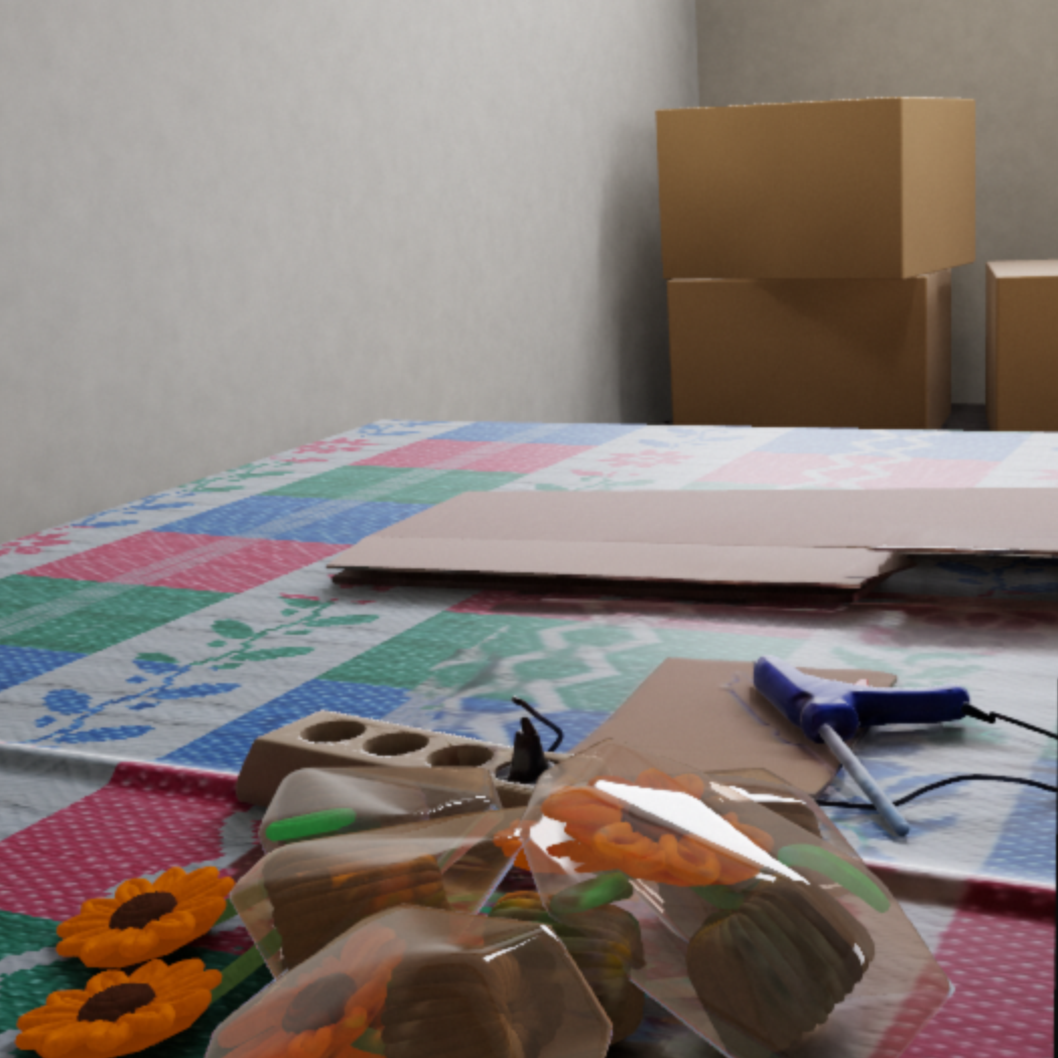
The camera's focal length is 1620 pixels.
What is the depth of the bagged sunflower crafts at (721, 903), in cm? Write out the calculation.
True size ≈ 18.5 cm
Opposite edges: (551, 768), (906, 1049)
Size in pixels = √((906 - 551)² + (1049 - 768)²) = 453 px
Distance = focal length · true size / size in pixels = 1620 · 18.5 / 453 = 66.2 cm
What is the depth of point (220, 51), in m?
1.956
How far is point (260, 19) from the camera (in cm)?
203.1
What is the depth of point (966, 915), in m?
0.744
